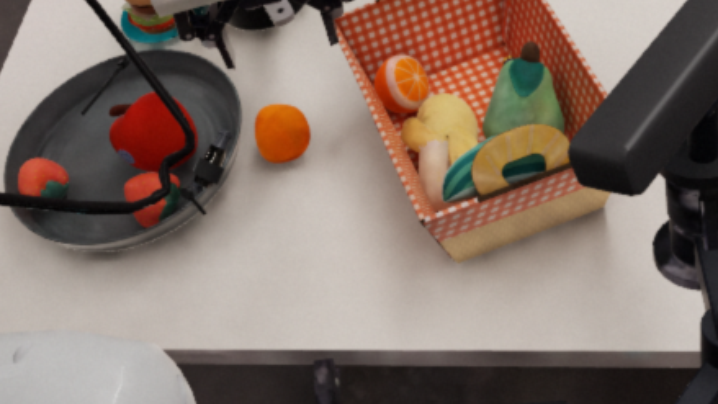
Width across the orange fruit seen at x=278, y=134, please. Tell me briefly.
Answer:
About 0.052 meters, judging by the image.
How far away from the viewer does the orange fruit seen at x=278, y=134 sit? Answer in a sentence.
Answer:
The camera is 1.050 meters from the orange fruit seen at x=278, y=134.
